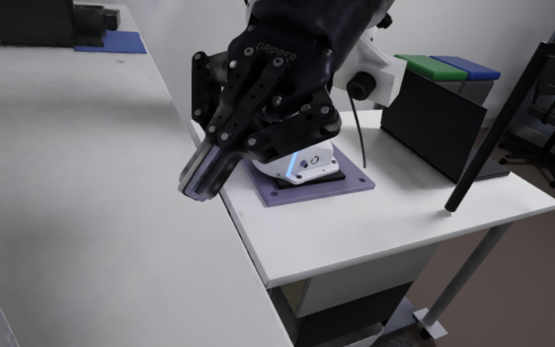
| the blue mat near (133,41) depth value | 1.06m. |
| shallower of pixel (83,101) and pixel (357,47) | Pixel (357,47). |
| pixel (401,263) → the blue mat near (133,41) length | 1.06m. |
